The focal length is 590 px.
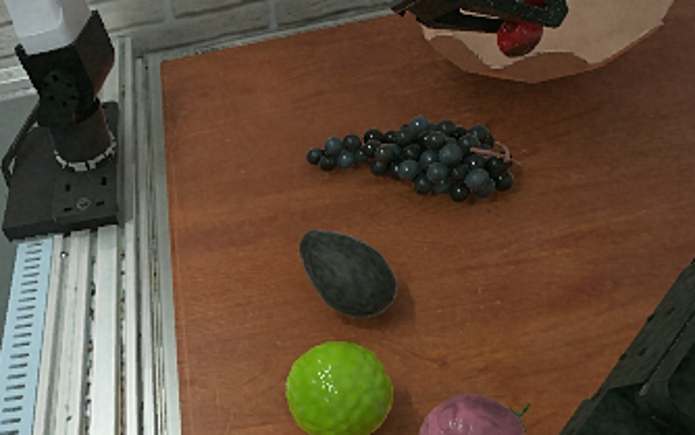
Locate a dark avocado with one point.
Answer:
(371,279)

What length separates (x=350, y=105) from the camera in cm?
73.5

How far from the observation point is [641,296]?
1.784 feet

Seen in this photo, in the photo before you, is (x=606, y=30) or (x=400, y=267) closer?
(x=400, y=267)

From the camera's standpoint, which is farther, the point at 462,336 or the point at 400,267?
the point at 400,267

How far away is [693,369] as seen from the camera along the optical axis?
16.1 cm

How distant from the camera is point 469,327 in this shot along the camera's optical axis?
511 mm

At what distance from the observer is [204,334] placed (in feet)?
1.606

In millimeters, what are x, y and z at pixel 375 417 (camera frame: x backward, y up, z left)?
(-394, -133, -14)

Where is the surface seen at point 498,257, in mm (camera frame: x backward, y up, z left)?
(-569, -40, -117)

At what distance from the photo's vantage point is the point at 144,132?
732 millimetres

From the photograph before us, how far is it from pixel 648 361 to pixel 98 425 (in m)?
0.384

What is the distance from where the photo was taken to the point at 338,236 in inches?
19.63

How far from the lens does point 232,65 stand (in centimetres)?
80.4

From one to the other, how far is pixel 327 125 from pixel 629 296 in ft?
1.100

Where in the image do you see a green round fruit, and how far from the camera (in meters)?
(361,388), 0.389 meters

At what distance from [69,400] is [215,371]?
125mm

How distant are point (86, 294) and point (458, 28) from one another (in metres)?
0.386
